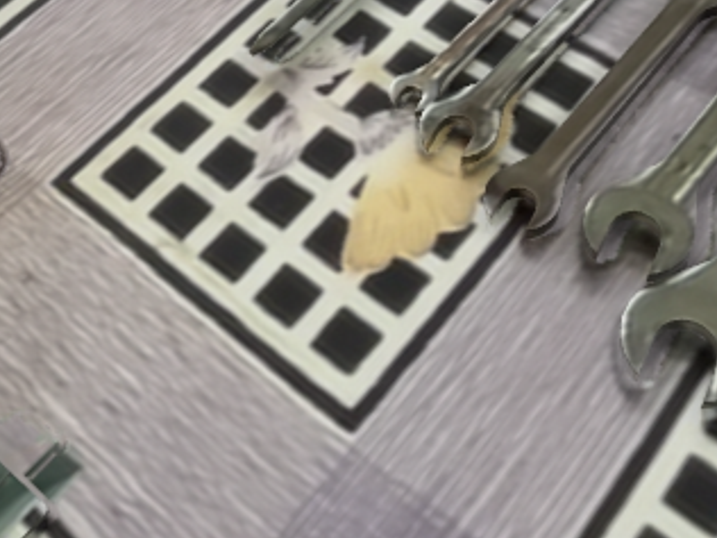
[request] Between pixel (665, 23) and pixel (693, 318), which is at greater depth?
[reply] I think pixel (665, 23).
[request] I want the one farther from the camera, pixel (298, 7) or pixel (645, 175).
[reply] It would be pixel (298, 7).
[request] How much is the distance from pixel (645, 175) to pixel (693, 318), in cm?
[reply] approx 4.3 centimetres
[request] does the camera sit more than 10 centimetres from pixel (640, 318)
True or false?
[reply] True
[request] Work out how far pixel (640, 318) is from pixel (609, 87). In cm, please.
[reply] Close to 7.3 centimetres.
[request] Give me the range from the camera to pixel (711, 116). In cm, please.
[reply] 26.6 centimetres.
